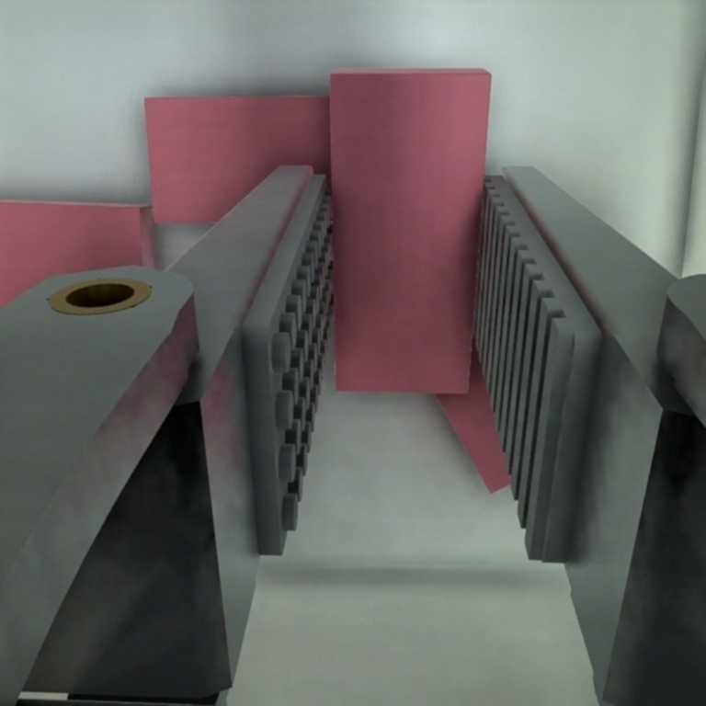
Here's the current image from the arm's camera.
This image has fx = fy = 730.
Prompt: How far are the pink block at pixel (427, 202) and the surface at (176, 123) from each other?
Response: That's roughly 4.7 cm.

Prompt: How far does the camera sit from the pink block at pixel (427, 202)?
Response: Around 9.7 cm.

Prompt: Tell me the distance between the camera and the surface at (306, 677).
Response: The surface at (306, 677) sits about 11.9 cm away.

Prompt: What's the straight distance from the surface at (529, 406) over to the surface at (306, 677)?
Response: Roughly 7.8 cm in a straight line.

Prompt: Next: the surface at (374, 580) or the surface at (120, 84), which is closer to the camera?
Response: I'd say the surface at (120, 84).

